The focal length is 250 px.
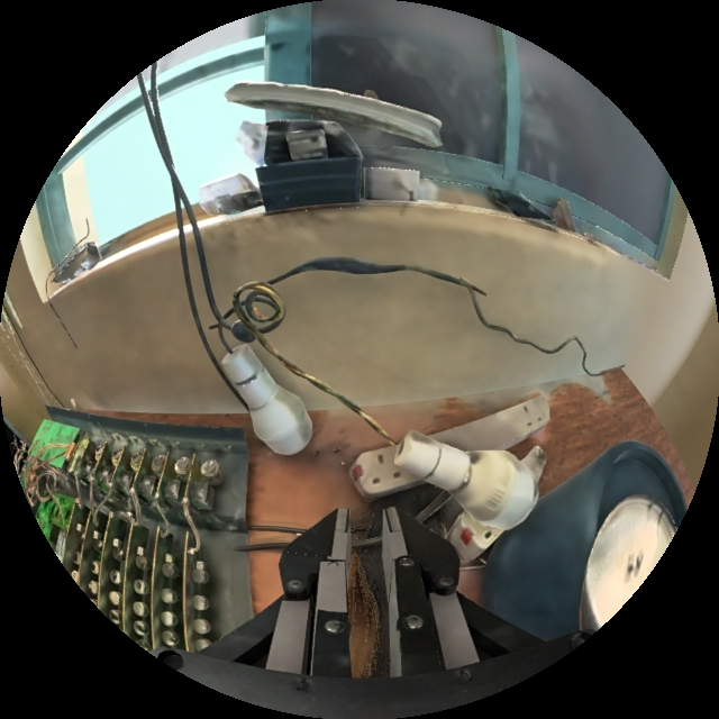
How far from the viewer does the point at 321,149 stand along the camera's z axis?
0.135m

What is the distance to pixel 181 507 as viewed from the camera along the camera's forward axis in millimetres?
183

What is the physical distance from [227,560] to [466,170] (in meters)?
0.459

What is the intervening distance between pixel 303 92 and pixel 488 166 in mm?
190

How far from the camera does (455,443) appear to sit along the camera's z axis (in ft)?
0.835

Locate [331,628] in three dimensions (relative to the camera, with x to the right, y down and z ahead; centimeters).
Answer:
(-0.7, 6.4, 3.4)

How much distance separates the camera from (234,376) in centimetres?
20.8

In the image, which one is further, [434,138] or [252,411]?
[252,411]

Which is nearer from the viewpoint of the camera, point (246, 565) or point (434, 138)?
point (434, 138)

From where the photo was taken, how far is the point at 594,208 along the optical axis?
18.9 cm

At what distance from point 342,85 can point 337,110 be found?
0.266 ft

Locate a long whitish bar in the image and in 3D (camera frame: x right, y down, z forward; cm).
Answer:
(393, 118), at (2.5, -17.3, 11.8)

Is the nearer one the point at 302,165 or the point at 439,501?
the point at 302,165

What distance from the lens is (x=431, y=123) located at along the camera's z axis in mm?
124

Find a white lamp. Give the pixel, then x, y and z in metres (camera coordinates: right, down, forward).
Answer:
(464, 474), at (0.083, 0.091, 0.170)

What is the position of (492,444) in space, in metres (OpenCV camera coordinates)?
(0.154, 0.098, 0.248)

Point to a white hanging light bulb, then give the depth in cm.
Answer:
(270, 407), 22.6 cm

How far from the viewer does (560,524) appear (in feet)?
0.330

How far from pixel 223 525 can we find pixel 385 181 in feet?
1.166

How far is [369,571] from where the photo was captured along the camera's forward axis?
0.166m

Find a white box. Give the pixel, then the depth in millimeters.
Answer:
(376, 188), 169 millimeters
